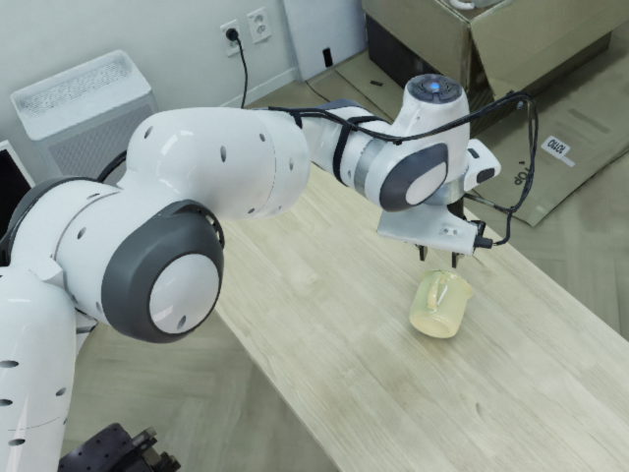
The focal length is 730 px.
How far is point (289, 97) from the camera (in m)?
2.749
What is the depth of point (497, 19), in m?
2.174
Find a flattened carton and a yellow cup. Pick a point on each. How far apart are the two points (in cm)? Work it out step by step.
Flattened carton: at (585, 134), depth: about 249.5 cm
Yellow cup: at (433, 301), depth: about 119.5 cm
Offset in the image plane: about 79.4 cm
Depth offset = 249.5 - 119.5 = 130.0 cm
Straight-line distance = sqrt(offset in the image plane^2 + depth offset^2) = sqrt(79.4^2 + 130.0^2) = 152.3 cm
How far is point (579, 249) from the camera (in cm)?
221.2
